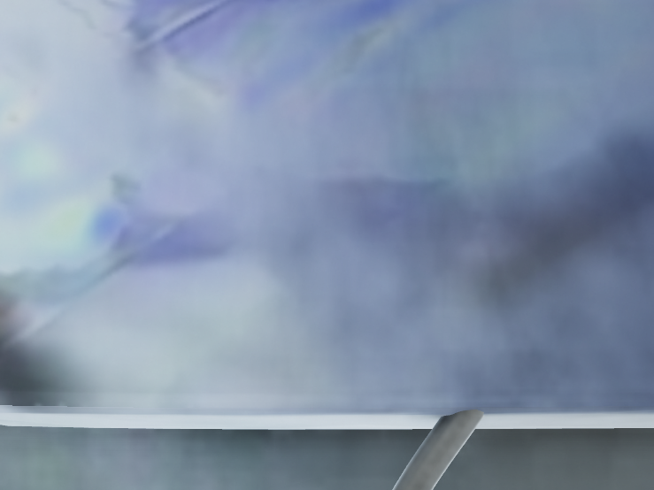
Operator: How far into the scene is pixel (312,206), counting from the camera?
Robot: 116 mm
Operator: What is the depth value of pixel (419,471)?
Robot: 108 mm
Operator: Okay, pixel (326,384) versus pixel (87,44): which one's closer to the camera?
Robot: Pixel (326,384)
Operator: How far away does pixel (259,125) sit from the point where this was shot?
Robot: 121 mm
Operator: What's the spatial distance between pixel (365,337) and pixel (257,87)?
Robot: 45 mm
Operator: At what distance from the camera does pixel (365,337) appear?
Robot: 109 mm
Operator: From this vantage point, how far off is pixel (257,87)?
Robot: 123 mm
Operator: Can you measure pixel (326,384) to pixel (259,125)?
Robot: 43 mm
